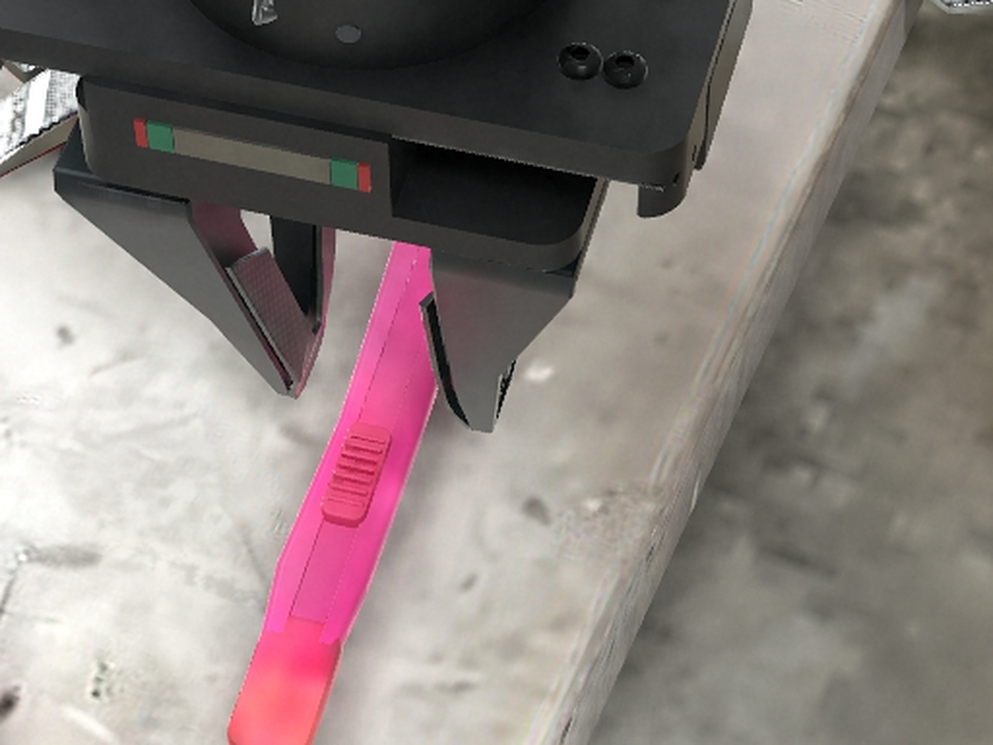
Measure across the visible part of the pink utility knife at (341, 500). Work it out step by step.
Real span ≈ 1.5 cm
Opposite edges: (308, 488), (393, 519)
Span in pixels = sqrt((393 - 308)^2 + (519 - 488)^2) = 90 px
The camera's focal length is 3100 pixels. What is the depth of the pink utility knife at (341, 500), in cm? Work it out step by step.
Distance = focal length * real span / span in pixels = 3100 * 1.5 / 90 = 51.7 cm
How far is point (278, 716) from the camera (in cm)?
48.7
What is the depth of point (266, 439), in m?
0.527
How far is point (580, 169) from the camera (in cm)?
40.3
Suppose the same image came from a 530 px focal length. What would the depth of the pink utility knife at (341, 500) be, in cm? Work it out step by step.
Distance = focal length * real span / span in pixels = 530 * 1.5 / 90 = 8.8 cm
